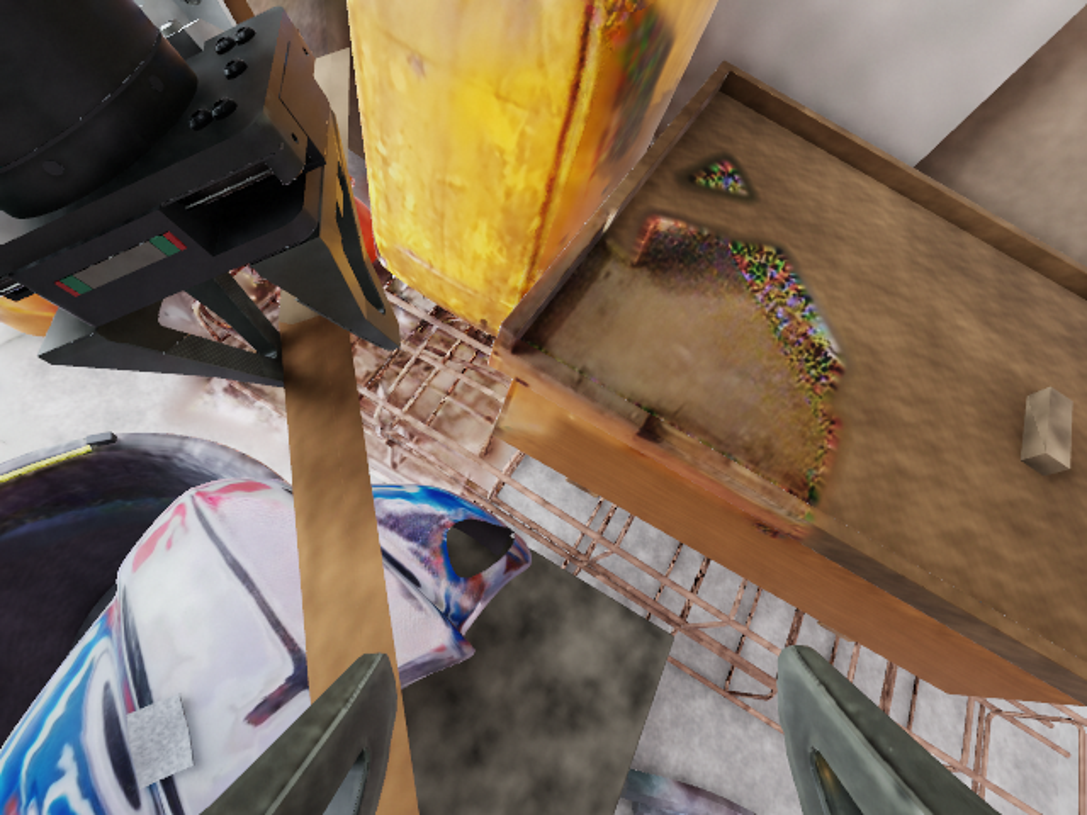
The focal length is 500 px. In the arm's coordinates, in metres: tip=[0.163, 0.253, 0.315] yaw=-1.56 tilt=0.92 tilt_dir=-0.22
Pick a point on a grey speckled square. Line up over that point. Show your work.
Grey speckled square: at (153, 761)
Spot straight below the gripper: (450, 651)
Error right in the picture ≈ -0.167 m
Error up in the picture ≈ -0.055 m
Picture right, in the arm's axes = (cos(yaw), sin(yaw)) = (cos(-1.56), sin(-1.56)) = (0.011, -1.000)
Picture up, in the arm's axes = (-sin(yaw), cos(yaw)) = (1.000, 0.011)
Move = error right × picture right + error up × picture up = -0.167 × (0.011, -1.000) + (-0.055) × (1.000, 0.011) = (-0.057, 0.166) m
New position = tip + move = (0.163, 0.253) + (-0.057, 0.166) = (0.106, 0.419) m
Length of the move = √((-0.057)² + 0.166²) = 0.176 m
Lined up already (within 0.02 m)? 0.176 ≥ 0.02, so no
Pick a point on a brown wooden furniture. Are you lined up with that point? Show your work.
Brown wooden furniture: at (867, 337)
Spot straight below the gripper: (450, 651)
Error right in the picture ≈ 0.294 m
Error up in the picture ≈ 0.221 m
Picture right, in the arm's axes = (cos(yaw), sin(yaw)) = (cos(-1.56), sin(-1.56)) = (0.011, -1.000)
Picture up, in the arm's axes = (-sin(yaw), cos(yaw)) = (1.000, 0.011)
Move = error right × picture right + error up × picture up = 0.294 × (0.011, -1.000) + 0.221 × (1.000, 0.011) = (0.224, -0.292) m
New position = tip + move = (0.163, 0.253) + (0.224, -0.292) = (0.387, -0.039) m
Length of the move = √(0.224² + (-0.292)²) = 0.368 m
Lined up (within 0.02 m)? 0.368 ≥ 0.02, so no
